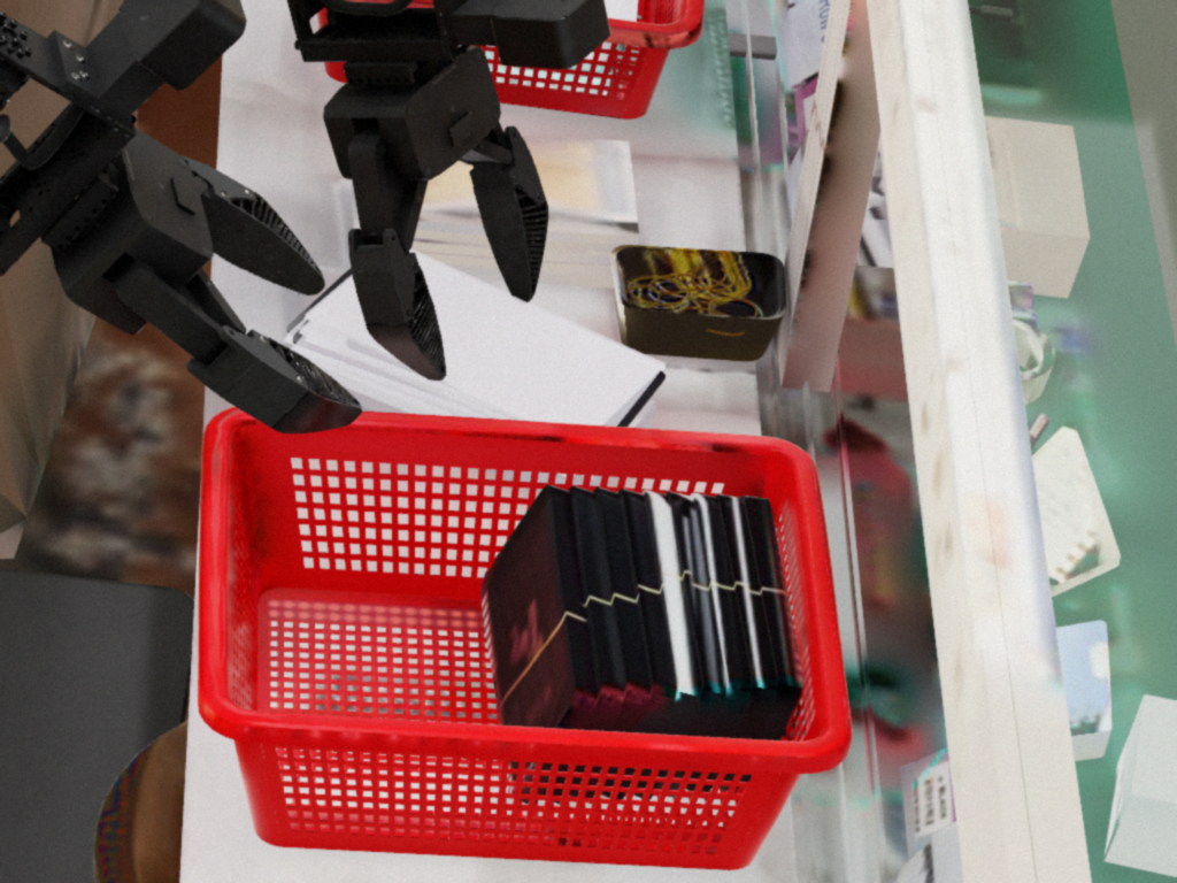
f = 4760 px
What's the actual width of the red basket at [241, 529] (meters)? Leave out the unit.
0.31
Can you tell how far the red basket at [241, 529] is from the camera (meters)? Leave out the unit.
2.41
